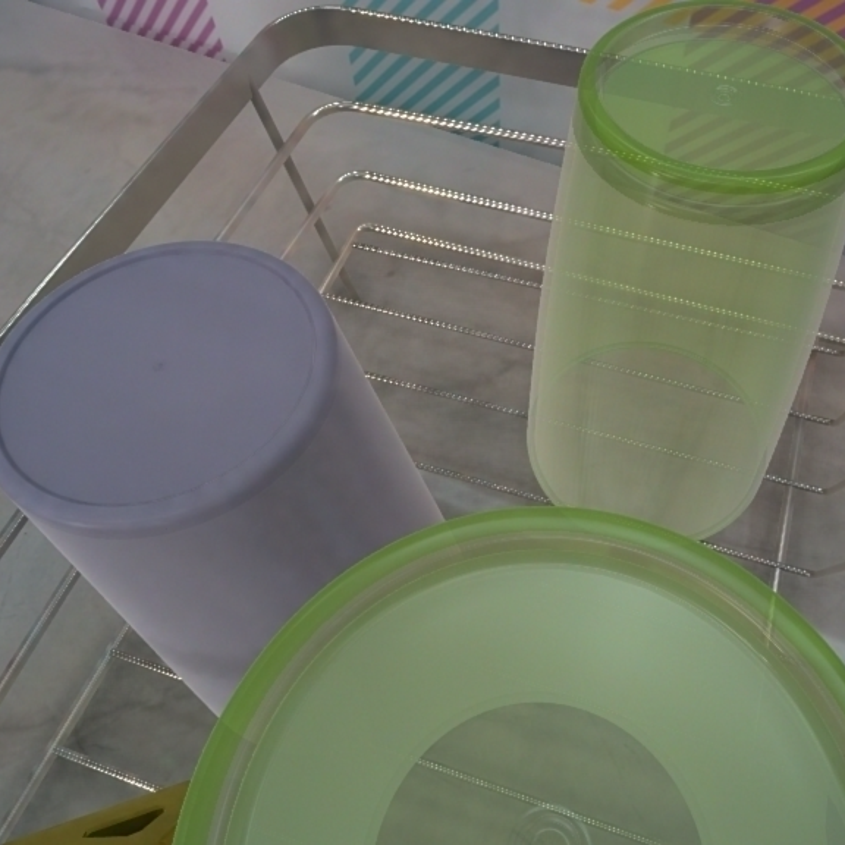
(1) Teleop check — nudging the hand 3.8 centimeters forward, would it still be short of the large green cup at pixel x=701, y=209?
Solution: yes
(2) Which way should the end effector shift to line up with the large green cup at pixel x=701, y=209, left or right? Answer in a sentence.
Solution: The lateral correction needed for the large green cup at pixel x=701, y=209 is to the right.
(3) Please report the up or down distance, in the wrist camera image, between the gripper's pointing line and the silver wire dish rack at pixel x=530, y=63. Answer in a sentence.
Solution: The gripper-frame vertical offset from the gripper line to the silver wire dish rack at pixel x=530, y=63 comes out to 10.2 centimeters up.
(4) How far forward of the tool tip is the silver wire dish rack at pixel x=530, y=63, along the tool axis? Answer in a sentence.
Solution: Ignoring sideways offset, the silver wire dish rack at pixel x=530, y=63 is ahead of the fingertips along the gripper's axis by 21.4 centimeters.
